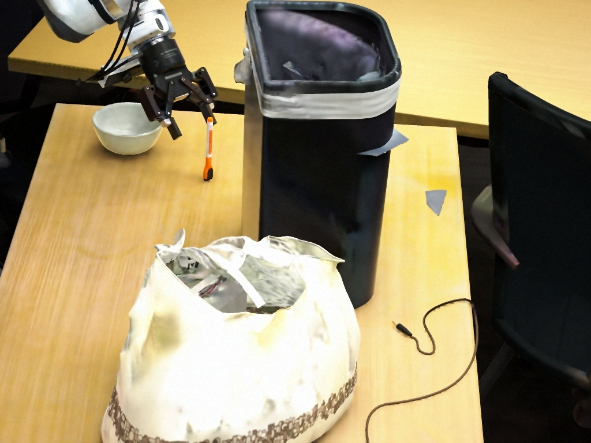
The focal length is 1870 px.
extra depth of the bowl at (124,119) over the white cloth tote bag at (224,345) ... 0.9 m
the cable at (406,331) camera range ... 2.9 m
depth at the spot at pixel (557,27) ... 3.9 m
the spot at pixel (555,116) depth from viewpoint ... 3.1 m
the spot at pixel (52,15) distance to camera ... 3.2 m
